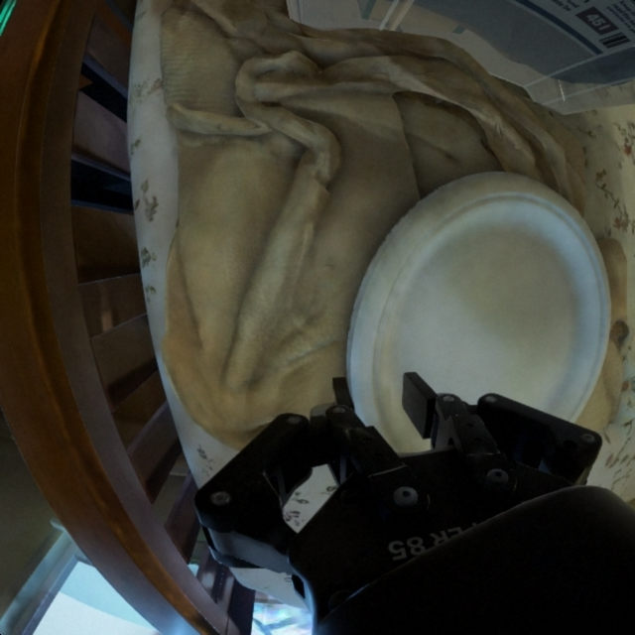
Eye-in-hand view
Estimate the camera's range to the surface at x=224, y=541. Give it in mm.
About 66 mm
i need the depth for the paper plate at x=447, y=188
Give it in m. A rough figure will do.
About 0.17 m
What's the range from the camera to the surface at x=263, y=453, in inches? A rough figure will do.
About 4 in
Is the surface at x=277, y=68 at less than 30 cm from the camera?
Yes
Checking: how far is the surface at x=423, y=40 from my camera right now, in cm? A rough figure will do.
About 14 cm
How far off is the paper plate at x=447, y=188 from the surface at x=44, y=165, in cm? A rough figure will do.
About 27 cm
